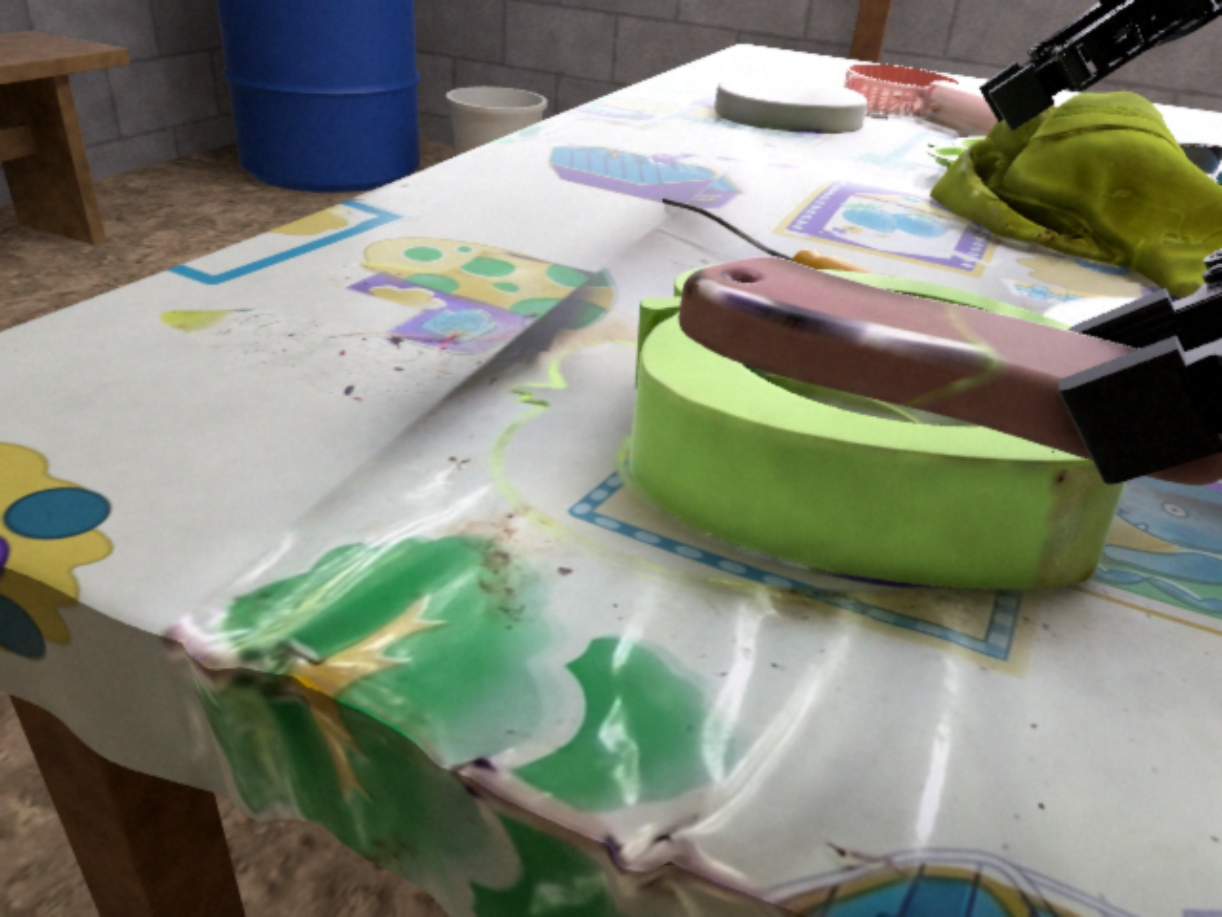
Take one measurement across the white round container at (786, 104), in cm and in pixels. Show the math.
Actual size ≈ 12.3 cm
Opposite edges: (716, 99), (864, 111)
Apparent size = √((864 − 716)² + (111 − 99)²) = 148 px
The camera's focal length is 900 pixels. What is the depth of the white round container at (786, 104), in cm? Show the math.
Depth = focal length × actual size / apparent size = 900 × 12.3 / 148 = 74.8 cm
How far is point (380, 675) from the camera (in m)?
0.209
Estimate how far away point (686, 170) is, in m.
0.620
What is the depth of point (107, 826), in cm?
37.0
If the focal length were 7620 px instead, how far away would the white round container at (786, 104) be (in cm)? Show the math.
Depth = focal length × actual size / apparent size = 7620 × 12.3 / 148 = 633.3 cm
